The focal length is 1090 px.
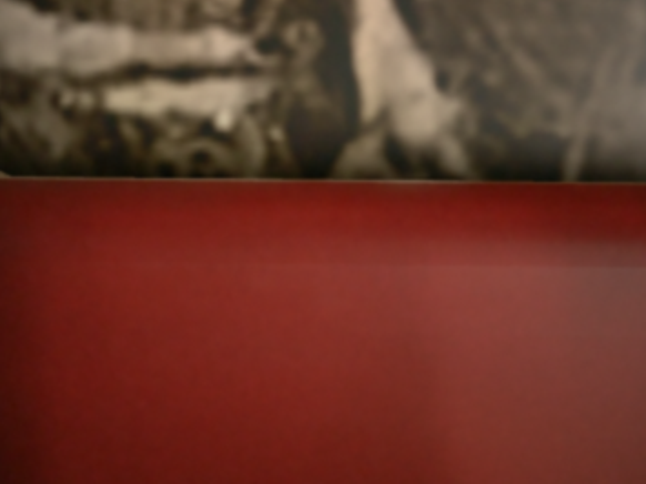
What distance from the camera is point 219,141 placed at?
0.381 feet

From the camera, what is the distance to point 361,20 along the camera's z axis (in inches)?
4.47

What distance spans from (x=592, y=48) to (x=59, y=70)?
5.6cm

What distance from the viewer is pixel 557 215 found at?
3.96 inches

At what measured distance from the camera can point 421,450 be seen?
0.337ft

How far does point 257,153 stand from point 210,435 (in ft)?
0.102

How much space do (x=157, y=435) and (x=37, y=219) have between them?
23mm

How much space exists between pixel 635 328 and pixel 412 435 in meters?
0.023

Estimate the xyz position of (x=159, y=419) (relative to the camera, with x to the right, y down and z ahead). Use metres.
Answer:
(-0.015, 0.017, 0.102)

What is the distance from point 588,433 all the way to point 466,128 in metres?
0.034

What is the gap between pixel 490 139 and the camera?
4.55 inches

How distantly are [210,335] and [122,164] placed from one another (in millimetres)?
26

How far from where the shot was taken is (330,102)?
4.54 inches

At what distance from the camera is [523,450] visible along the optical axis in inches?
4.04

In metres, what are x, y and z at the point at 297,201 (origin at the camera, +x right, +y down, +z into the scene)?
(-0.002, -0.004, 0.102)

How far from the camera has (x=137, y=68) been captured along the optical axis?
0.377 ft

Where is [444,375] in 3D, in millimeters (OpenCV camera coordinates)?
(11, 12, 101)

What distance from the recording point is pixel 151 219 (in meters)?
0.101
